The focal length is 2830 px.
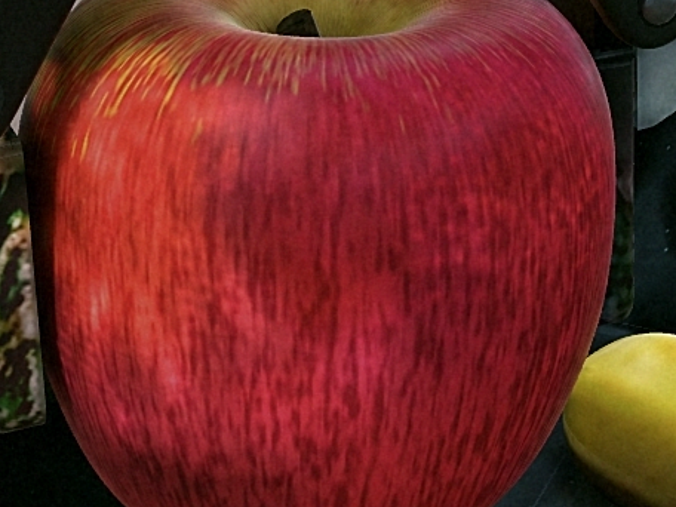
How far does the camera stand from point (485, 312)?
12.84 inches

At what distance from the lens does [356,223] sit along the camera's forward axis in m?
0.317

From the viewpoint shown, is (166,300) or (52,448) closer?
(166,300)

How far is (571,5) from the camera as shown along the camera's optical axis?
0.359m

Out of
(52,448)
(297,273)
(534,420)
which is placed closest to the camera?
(297,273)

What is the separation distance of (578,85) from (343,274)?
38 mm

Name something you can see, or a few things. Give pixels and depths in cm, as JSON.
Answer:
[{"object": "red apple", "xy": [217, 114], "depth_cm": 31.8}]

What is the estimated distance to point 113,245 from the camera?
326mm

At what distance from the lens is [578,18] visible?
0.358 meters

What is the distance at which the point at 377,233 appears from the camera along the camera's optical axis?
31.7 cm

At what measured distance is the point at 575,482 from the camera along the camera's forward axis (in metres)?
0.628

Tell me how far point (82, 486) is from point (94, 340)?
19.3cm

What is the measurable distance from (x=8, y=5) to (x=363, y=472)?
6.9cm

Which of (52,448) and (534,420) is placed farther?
(52,448)

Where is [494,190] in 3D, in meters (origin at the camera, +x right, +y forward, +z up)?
(0.018, 0.321, 0.007)

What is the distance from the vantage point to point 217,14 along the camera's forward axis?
1.114ft

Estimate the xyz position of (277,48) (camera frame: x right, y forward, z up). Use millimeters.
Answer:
(-7, 323, 23)
